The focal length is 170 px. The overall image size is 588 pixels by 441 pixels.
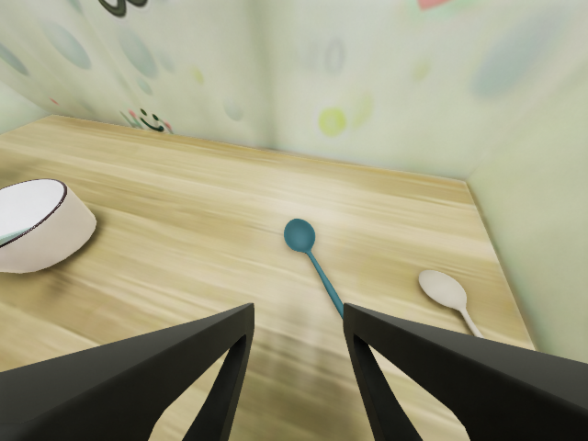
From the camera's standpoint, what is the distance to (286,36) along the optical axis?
0.720 ft

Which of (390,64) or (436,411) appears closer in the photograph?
(436,411)

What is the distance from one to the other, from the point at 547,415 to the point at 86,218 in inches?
14.31

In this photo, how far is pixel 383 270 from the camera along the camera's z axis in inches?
8.19

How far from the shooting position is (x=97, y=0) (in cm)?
23.8

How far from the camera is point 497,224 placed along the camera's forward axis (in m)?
0.23

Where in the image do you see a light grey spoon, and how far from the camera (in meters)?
(437, 280), 0.188 meters

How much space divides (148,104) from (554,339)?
0.66 metres

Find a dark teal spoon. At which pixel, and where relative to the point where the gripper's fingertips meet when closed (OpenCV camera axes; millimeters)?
(300,233), offset (7, -29, 146)

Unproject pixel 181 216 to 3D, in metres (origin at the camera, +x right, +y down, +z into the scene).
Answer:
(-0.168, -0.006, 0.259)

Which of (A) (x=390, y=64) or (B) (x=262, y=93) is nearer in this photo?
(A) (x=390, y=64)

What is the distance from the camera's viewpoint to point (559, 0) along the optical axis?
15.4cm

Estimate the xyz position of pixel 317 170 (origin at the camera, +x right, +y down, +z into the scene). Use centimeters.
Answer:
(4.3, -9.2, 32.0)

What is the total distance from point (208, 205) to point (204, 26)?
23.4 centimetres

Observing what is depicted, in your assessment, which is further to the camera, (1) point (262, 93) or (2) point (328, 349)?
(1) point (262, 93)

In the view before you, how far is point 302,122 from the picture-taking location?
29.7 centimetres

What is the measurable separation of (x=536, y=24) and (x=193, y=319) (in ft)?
1.45

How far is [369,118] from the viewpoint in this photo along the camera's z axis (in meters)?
0.27

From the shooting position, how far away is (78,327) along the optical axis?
0.18 m
